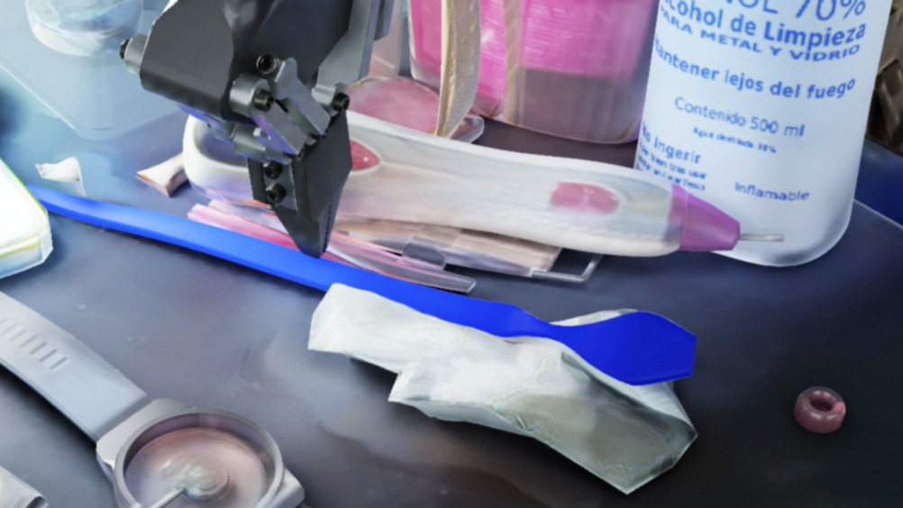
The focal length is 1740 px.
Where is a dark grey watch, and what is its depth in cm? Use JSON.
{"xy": [162, 446], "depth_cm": 49.2}
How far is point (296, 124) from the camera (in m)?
0.474
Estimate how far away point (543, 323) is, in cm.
53.0
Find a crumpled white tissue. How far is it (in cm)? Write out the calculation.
Location: (539, 387)
Opposite edges: (316, 308), (684, 451)
Apparent size = sqrt((684 - 316)^2 + (451 - 308)^2) = 395 px
Actual size: about 11.8 cm
Depth = focal length * actual size / apparent size = 1740 * 11.8 / 395 = 52.0 cm
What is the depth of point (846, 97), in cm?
53.7
